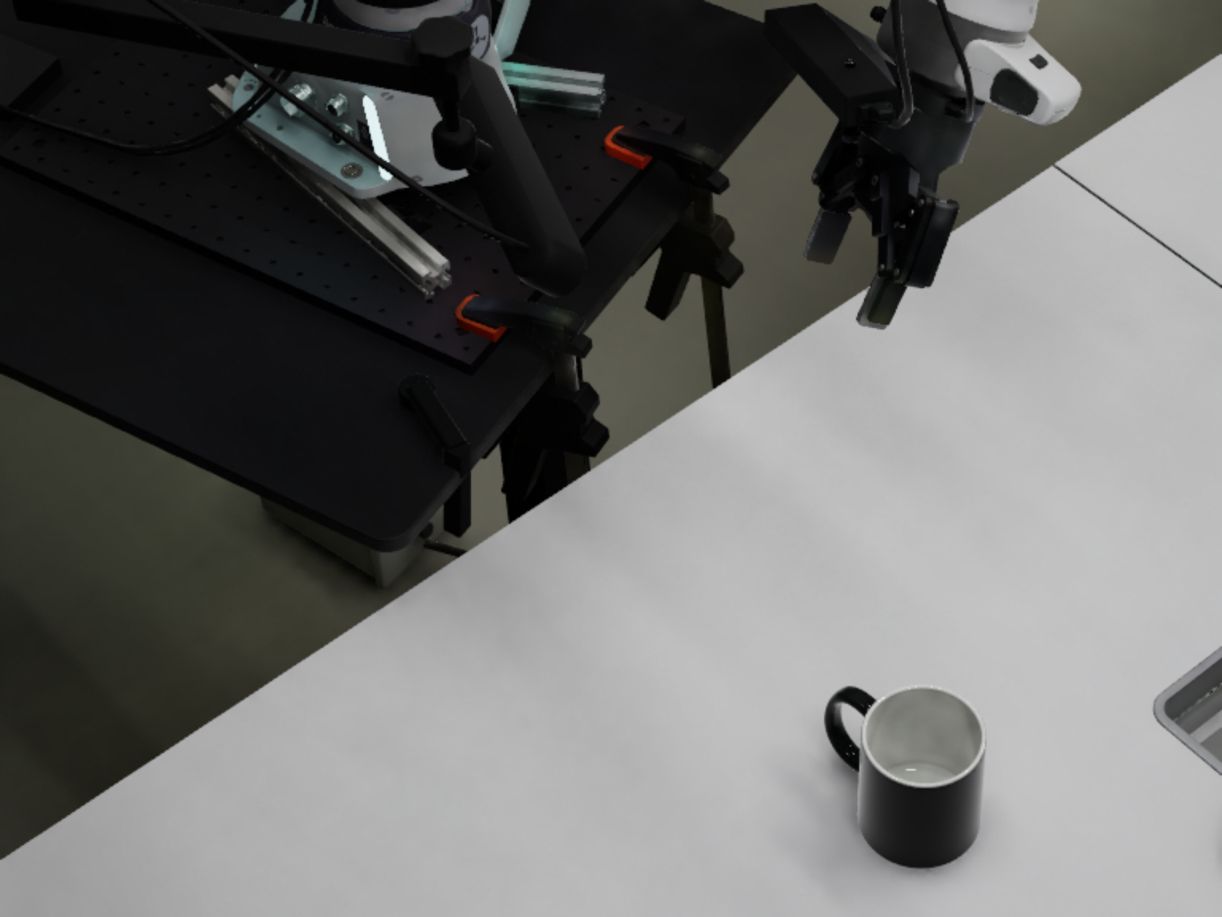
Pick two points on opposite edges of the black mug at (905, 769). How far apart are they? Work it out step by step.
Physical size ≈ 12.1 cm
Opposite edges: (905, 686), (905, 865)
Apparent size = 865 − 686 = 179 px
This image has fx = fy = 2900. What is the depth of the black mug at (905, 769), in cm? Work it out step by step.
Distance = focal length × physical size / apparent size = 2900 × 12.1 / 179 = 196.0 cm
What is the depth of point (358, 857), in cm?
195.9
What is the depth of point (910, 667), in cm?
203.7
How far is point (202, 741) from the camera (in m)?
2.027
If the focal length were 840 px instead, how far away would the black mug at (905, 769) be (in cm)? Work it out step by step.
Distance = focal length × physical size / apparent size = 840 × 12.1 / 179 = 56.8 cm
